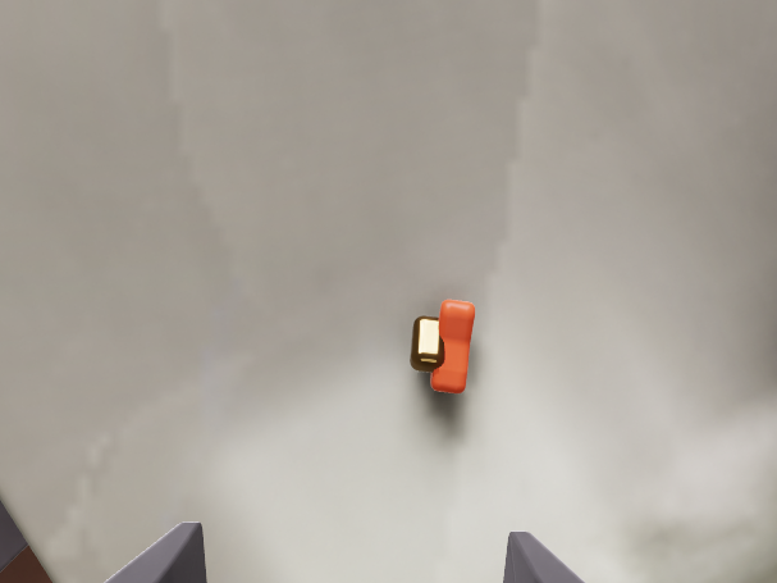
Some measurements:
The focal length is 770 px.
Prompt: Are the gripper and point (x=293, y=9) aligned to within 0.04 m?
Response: No

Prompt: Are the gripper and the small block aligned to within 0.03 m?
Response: Yes

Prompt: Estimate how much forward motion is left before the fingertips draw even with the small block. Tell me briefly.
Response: Roughly 0.080 m ahead of the tips.

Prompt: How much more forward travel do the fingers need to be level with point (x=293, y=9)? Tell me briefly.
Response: About 0.115 m.

